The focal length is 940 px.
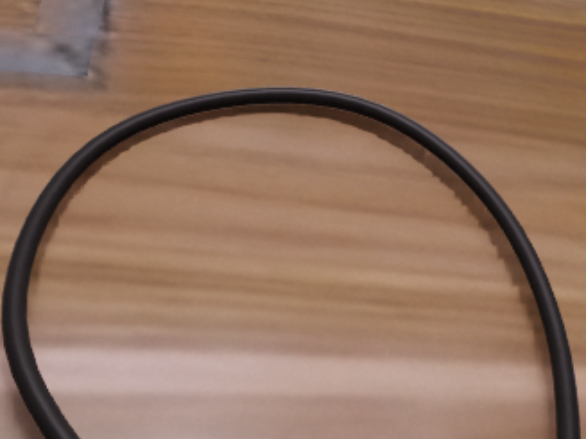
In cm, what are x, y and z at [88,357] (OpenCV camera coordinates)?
(-4.3, 2.9, 21.2)

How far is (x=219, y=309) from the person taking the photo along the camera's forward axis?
0.224 metres

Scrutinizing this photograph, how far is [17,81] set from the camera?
265mm

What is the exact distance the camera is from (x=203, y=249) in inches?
9.25

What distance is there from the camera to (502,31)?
31.4 centimetres

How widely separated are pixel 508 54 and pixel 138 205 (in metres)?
0.137

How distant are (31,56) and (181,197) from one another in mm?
67

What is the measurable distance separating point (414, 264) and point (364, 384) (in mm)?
38

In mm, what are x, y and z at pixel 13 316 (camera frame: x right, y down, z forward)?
(-57, 19, 204)

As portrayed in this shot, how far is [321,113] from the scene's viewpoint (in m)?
0.273

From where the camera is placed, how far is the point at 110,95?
26.6 centimetres

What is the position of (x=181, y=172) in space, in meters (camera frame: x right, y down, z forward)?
(-0.029, -0.013, 0.251)

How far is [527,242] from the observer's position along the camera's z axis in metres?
0.236

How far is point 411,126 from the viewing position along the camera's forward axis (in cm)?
26.3

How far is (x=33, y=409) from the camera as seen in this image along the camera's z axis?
191 millimetres
